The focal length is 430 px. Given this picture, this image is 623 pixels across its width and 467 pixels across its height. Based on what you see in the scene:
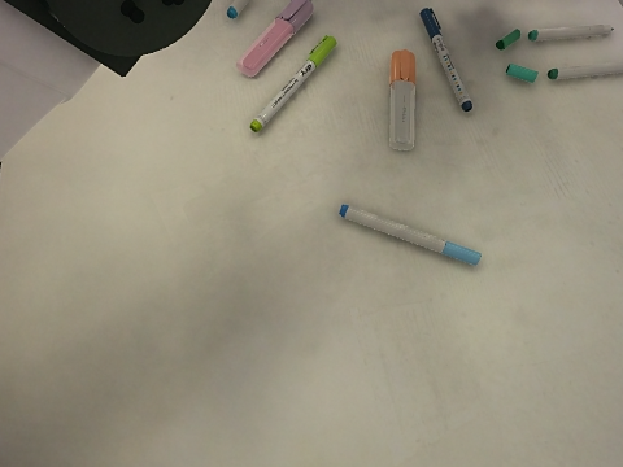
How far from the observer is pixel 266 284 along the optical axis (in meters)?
0.349

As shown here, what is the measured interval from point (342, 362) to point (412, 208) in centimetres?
15.1

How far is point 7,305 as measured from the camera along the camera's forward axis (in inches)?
13.07

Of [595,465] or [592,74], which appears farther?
[592,74]

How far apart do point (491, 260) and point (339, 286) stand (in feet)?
0.445

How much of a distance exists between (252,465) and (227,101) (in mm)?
319

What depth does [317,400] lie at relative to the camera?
1.025ft

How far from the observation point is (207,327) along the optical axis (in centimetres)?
33.2

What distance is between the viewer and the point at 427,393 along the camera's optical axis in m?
0.318

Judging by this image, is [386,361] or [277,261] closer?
[386,361]

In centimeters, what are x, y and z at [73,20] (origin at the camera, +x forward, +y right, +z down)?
(13.2, -7.1, -6.4)

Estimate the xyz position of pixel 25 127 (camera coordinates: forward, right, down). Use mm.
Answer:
(166, -106, -39)

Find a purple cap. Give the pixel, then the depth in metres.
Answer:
(293, 14), 0.464 metres

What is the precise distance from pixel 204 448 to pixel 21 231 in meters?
0.227

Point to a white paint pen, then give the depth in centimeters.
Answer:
(583,69), 46.2 centimeters

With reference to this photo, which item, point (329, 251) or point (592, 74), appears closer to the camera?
point (329, 251)

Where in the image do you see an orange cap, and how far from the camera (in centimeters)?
(405, 66), 43.6 centimeters

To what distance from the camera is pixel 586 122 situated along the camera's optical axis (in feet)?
1.455

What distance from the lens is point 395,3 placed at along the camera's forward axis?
0.508 meters

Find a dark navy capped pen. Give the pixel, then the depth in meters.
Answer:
[451,73], 0.450 meters

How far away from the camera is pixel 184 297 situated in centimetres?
34.1

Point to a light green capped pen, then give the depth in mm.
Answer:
[292,83], 428 mm
